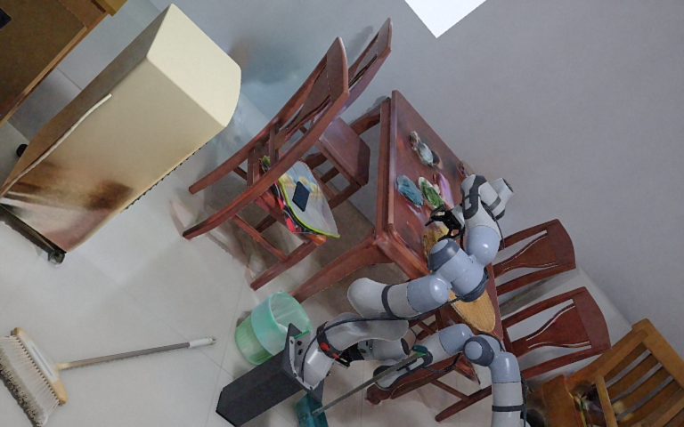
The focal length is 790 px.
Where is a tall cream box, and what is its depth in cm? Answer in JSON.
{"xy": [178, 60], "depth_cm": 229.9}
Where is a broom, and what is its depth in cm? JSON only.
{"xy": [28, 371], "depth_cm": 227.3}
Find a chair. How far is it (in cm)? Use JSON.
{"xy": [585, 326], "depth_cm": 389.7}
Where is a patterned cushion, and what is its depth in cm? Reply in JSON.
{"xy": [321, 216], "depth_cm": 333.0}
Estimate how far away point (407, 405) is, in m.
3.988
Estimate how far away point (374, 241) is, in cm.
319.1
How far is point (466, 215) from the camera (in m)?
2.597
